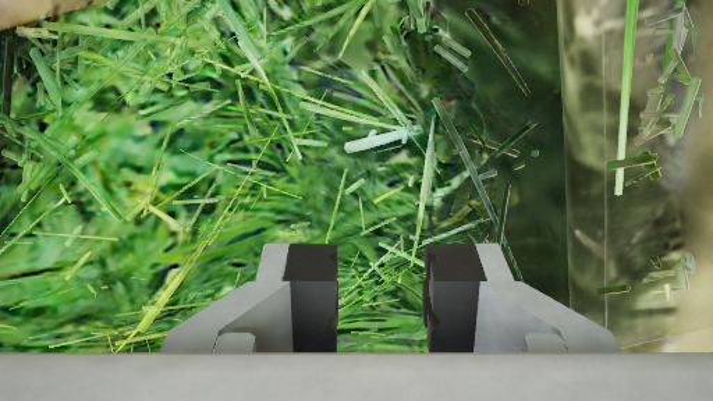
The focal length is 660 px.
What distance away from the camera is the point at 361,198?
455 mm

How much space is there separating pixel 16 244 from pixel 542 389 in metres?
0.373

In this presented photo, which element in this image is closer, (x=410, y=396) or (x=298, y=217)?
(x=410, y=396)

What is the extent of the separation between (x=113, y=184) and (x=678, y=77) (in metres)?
0.329

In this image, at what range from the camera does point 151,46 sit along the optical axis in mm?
413

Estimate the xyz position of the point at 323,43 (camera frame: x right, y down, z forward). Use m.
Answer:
(-0.021, -0.099, 0.417)

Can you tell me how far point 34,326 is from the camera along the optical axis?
382 millimetres

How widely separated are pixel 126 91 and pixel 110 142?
0.112 ft

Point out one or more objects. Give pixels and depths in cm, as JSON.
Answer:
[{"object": "chive stalk", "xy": [631, 11], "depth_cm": 36.7}]

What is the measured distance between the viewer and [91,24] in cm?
40.5

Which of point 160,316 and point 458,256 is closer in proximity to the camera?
point 458,256

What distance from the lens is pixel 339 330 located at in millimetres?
491

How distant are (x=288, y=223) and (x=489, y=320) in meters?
0.348

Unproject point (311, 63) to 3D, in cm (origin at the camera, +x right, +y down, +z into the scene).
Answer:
(-3.0, -9.0, 43.4)

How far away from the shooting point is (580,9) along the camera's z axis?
37.0cm

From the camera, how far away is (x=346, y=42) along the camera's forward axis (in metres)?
0.422

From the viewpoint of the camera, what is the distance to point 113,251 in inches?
15.45

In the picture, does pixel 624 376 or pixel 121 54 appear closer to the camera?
pixel 624 376
